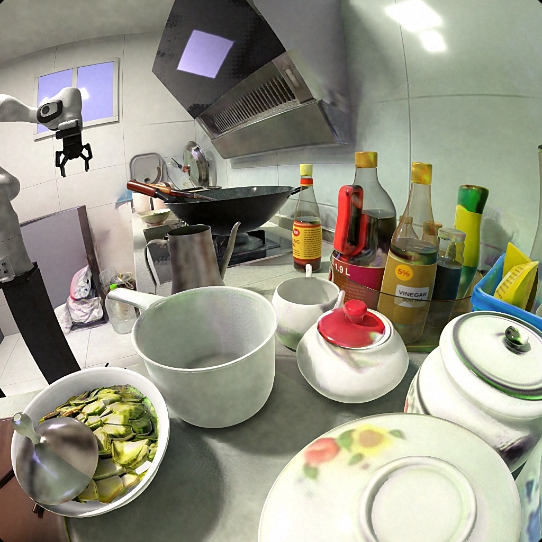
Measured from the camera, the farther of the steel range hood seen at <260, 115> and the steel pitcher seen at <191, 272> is the steel range hood.
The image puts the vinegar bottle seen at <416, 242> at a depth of 11.0 inches.
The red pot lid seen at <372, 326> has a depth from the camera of 10.1 inches.
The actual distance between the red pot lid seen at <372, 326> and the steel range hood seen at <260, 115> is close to 35.4 inches.
